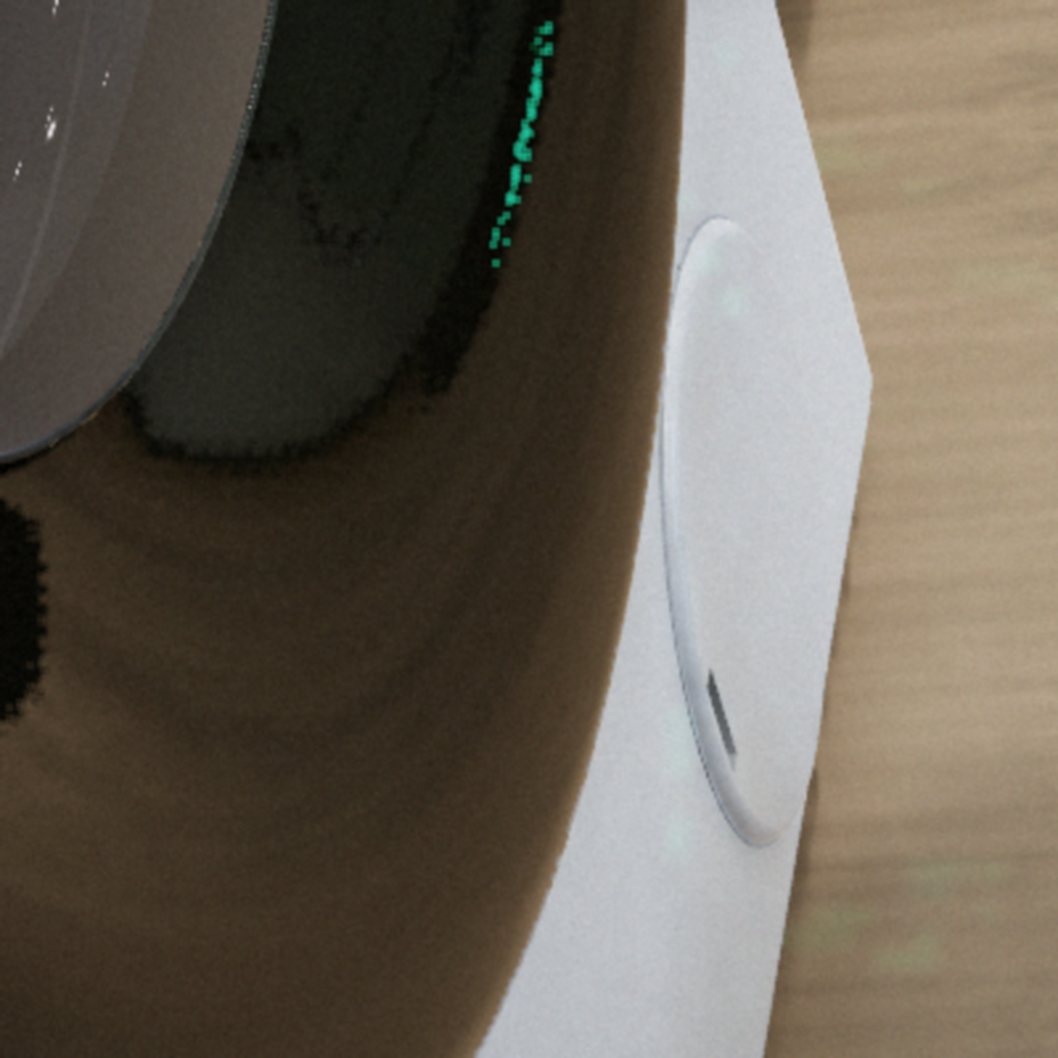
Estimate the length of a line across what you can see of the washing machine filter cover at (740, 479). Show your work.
Actual size ≈ 10.9 cm
Edge pixels: (721, 219), (768, 840)
Apparent size = √((768 - 721)² + (840 - 219)²) = 623 px
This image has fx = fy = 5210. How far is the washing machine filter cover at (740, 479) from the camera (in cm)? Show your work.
Depth = focal length · actual size / apparent size = 5210 · 10.9 / 623 = 91.2 cm
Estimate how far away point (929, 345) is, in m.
1.07
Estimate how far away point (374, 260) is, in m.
0.65
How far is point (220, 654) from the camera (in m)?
0.57
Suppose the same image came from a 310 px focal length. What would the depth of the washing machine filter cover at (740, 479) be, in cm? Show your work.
Depth = focal length · actual size / apparent size = 310 · 10.9 / 623 = 5.4 cm
